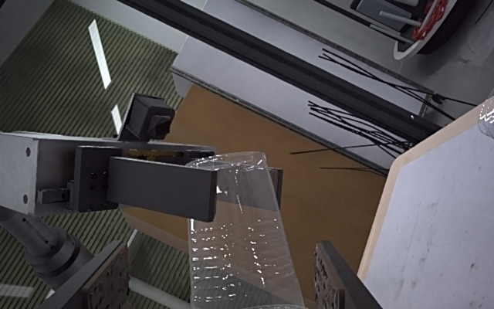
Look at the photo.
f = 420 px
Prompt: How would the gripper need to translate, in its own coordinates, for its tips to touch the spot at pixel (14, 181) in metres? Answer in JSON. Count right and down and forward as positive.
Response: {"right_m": -0.125, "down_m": -0.025, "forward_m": 0.069}

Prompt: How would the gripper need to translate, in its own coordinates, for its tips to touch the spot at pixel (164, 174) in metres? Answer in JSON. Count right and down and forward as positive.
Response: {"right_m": -0.034, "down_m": -0.032, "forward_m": 0.050}

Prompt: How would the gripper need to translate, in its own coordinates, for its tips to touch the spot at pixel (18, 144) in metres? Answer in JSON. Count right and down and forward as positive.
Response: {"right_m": -0.121, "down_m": -0.047, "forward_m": 0.070}

